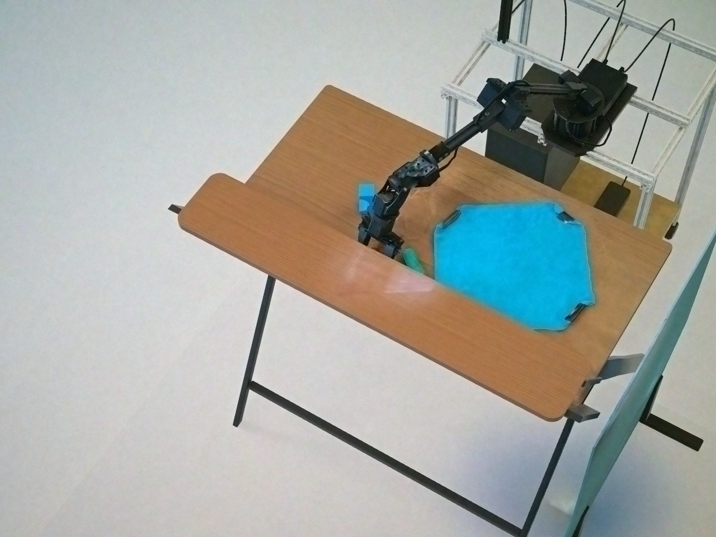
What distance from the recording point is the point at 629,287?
2.66 meters

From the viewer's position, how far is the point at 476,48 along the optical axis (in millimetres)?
3054

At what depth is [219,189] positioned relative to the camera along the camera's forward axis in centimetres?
264.3

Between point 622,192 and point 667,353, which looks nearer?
point 667,353

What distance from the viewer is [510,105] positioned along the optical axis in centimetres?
260.3

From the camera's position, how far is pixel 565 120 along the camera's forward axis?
2816mm

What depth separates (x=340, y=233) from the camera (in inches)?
101.66

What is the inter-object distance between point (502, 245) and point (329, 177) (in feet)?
1.27

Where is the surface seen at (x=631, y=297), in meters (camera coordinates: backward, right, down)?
(-2.650, 0.531, 0.057)

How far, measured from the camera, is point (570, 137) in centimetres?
286.4

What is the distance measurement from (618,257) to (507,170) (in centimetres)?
30.0

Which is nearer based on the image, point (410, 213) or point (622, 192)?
point (410, 213)

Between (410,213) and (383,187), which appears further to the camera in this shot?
(410,213)

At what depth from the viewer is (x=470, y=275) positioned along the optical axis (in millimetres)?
2678

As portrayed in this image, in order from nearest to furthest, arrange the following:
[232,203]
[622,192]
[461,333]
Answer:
[461,333], [232,203], [622,192]

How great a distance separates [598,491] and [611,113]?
35.54 inches

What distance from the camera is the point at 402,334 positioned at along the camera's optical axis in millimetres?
2459

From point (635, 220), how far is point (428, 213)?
519mm

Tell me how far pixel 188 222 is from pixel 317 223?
245 millimetres

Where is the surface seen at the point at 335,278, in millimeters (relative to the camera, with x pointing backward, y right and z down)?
(-2526, -41, 19)

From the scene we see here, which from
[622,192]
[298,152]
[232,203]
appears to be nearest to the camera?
[232,203]

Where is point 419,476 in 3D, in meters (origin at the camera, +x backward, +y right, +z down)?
(-3.103, 0.140, 0.472)

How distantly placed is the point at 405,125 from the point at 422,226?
0.868 ft
